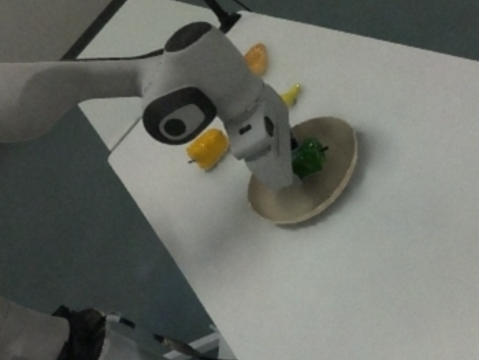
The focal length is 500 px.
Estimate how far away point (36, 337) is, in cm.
105.3
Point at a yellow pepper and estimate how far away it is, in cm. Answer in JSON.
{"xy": [207, 145], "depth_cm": 107.8}
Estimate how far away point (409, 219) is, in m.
0.711
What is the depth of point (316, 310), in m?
0.727
